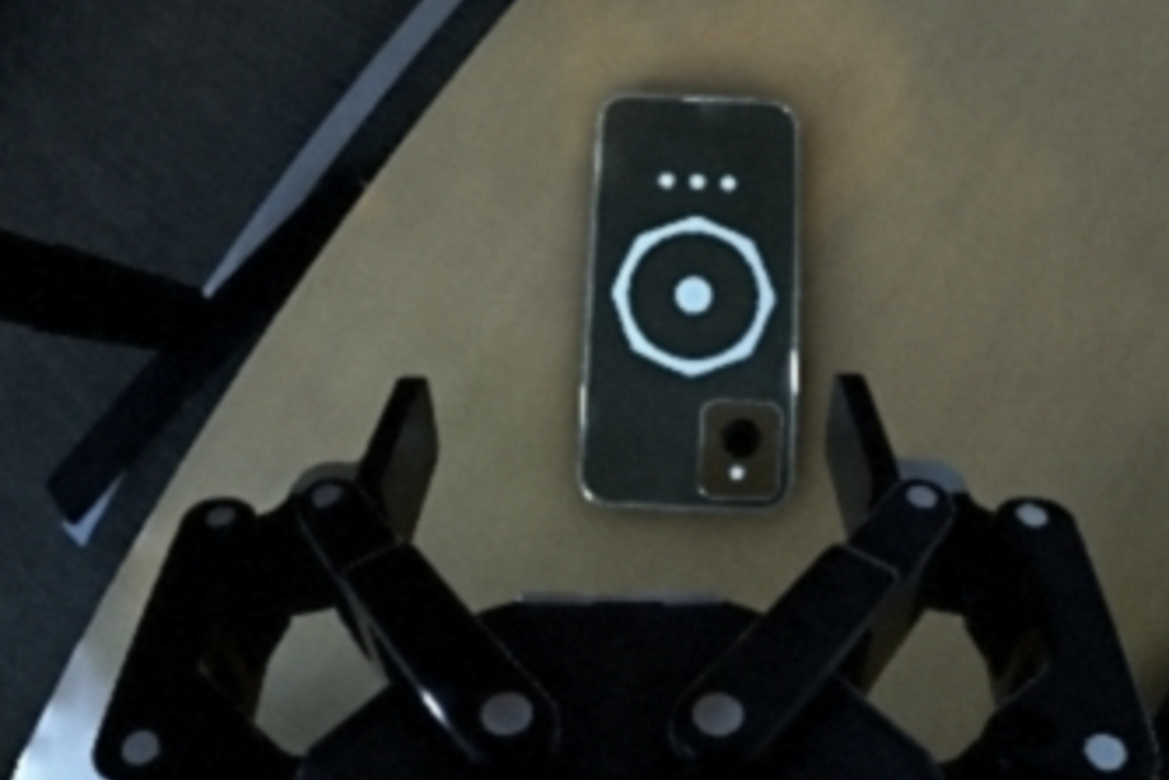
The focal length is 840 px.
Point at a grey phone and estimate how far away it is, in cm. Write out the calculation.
Pixel: (673, 257)
Opposite edges: (684, 510), (700, 98)
Size in the image = sqrt((700 - 684)^2 + (510 - 98)^2) = 412 px
True size ≈ 14.7 cm
Distance from the camera = focal length * true size / size in the image = 840 * 14.7 / 412 = 30.0 cm
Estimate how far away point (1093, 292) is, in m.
0.301
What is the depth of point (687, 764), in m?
0.090
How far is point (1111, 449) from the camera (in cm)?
29.1
